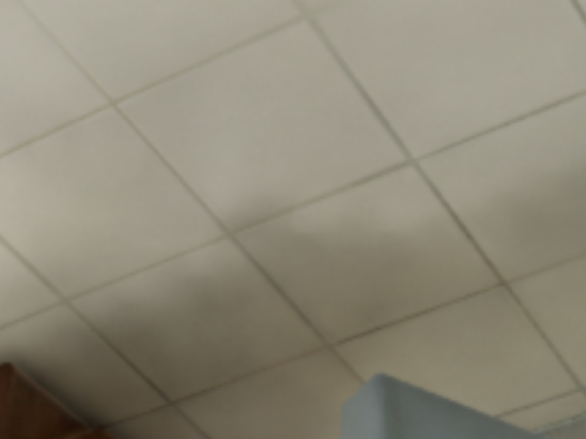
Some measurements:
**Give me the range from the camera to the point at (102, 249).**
About 90.0 centimetres.

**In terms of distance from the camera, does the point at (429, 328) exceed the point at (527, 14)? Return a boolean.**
True

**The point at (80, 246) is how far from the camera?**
About 89.8 centimetres.

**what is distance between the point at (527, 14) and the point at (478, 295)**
About 20.2 centimetres.

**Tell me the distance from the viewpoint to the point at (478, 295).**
About 92.9 centimetres.

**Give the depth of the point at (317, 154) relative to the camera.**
About 84.7 centimetres.

